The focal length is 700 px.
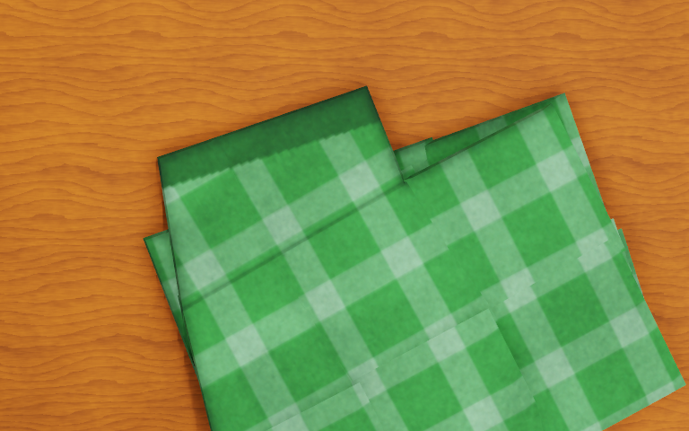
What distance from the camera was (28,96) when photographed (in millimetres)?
306

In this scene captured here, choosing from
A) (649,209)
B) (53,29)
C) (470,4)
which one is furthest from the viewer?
(649,209)

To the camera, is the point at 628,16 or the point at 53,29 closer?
the point at 53,29

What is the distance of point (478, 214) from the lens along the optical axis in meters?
0.324

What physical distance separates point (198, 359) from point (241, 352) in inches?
0.78

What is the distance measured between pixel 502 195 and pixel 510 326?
0.199ft

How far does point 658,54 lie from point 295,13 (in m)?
0.175

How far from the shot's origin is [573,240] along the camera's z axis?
326 mm

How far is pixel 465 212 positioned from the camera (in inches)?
12.73

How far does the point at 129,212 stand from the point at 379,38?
0.139 m

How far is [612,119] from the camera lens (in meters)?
0.341

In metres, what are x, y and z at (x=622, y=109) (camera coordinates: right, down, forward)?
(0.134, -0.051, 0.340)

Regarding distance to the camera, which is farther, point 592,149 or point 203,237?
point 592,149

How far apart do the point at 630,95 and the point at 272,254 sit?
188mm

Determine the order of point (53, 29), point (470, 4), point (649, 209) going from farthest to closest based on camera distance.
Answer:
point (649, 209)
point (470, 4)
point (53, 29)

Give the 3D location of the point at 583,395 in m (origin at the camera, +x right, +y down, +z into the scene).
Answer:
(0.112, 0.084, 0.329)

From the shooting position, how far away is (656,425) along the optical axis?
1.227 feet

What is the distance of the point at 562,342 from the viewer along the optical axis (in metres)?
0.327

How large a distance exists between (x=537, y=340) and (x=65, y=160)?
22.9 centimetres

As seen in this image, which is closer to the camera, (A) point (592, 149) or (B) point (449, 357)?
(B) point (449, 357)

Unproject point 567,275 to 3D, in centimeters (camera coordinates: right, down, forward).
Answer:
(10.3, 2.8, 32.5)

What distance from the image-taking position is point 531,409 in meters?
0.327

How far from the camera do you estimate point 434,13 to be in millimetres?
321
